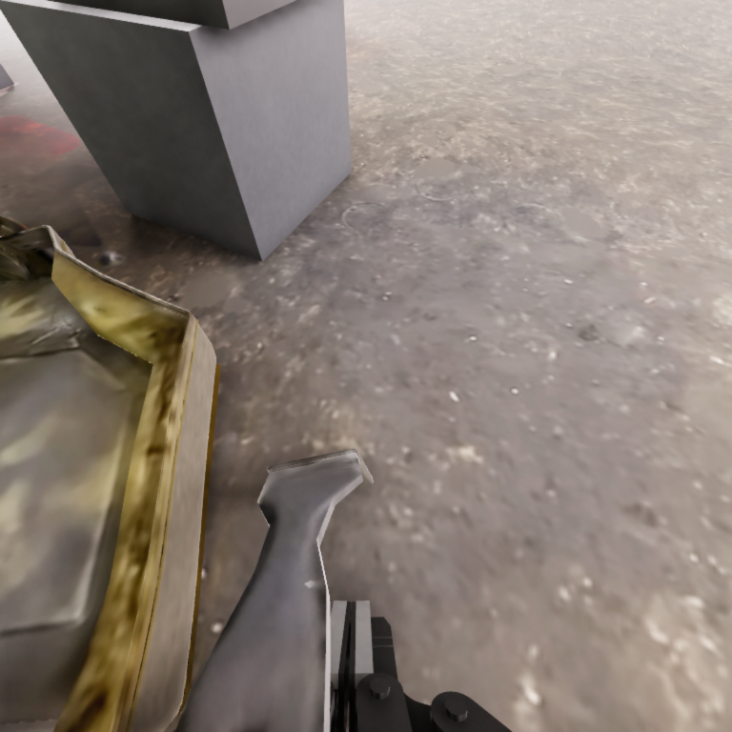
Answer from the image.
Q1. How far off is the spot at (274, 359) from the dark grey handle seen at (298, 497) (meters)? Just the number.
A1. 0.111

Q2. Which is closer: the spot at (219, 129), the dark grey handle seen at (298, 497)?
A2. dark grey handle seen at (298, 497)

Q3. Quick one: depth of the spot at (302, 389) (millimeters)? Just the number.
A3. 205

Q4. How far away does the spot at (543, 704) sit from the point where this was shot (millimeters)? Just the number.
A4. 129

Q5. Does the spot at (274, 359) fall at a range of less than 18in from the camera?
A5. yep

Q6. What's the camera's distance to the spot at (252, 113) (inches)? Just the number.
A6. 8.0

